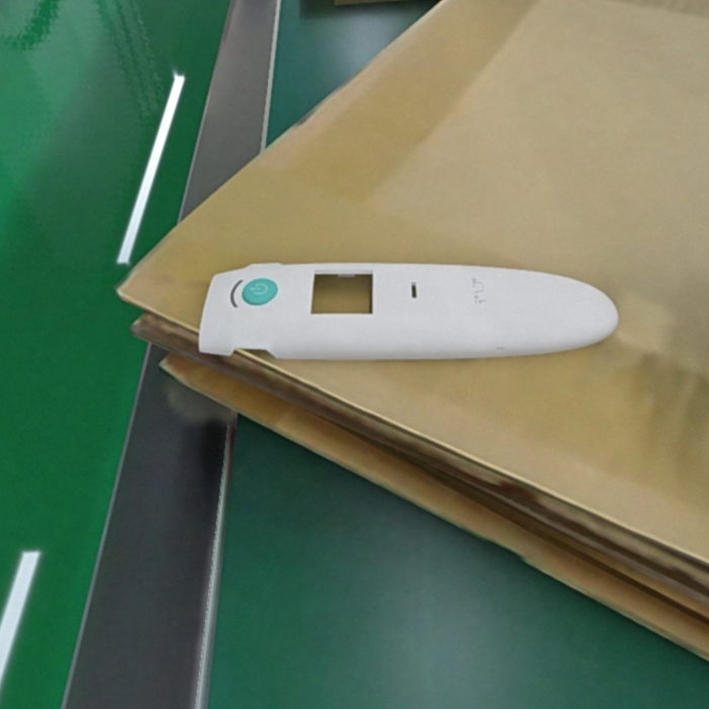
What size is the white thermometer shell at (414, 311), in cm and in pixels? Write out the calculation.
Real size ≈ 13.4 cm
Endpoints: (203, 311), (616, 311)
Apparent size = 616 - 203 = 413 px
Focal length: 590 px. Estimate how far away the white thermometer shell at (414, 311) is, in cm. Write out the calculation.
Distance from the camera = focal length * real size / apparent size = 590 * 13.4 / 413 = 19.1 cm
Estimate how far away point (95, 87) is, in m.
0.41
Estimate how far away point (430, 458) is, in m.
0.18
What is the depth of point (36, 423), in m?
0.24
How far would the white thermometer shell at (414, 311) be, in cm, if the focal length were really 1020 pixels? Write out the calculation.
Distance from the camera = focal length * real size / apparent size = 1020 * 13.4 / 413 = 33.1 cm
